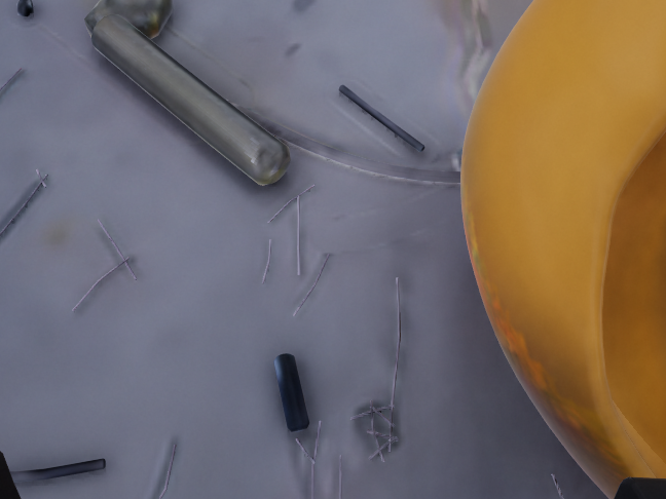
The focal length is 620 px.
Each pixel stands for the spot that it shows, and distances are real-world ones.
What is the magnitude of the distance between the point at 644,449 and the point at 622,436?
0.065ft

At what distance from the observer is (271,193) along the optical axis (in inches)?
10.40

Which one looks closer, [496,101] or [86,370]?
[496,101]

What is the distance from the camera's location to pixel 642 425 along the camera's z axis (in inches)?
7.12

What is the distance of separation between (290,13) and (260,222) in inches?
4.87

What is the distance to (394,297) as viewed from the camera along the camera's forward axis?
244 millimetres

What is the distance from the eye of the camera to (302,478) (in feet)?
0.695

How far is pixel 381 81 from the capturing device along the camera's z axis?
11.66 inches

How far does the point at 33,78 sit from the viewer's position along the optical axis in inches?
11.36

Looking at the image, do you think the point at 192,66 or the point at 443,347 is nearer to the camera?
the point at 443,347

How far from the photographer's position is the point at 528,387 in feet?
0.498

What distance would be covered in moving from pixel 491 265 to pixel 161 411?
12.8cm

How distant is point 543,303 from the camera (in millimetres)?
142

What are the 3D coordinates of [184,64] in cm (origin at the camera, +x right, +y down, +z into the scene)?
(-7.1, -8.9, 29.6)

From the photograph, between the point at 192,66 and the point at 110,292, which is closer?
the point at 110,292

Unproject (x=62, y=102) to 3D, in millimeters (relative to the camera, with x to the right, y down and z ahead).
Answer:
(-125, -68, 283)
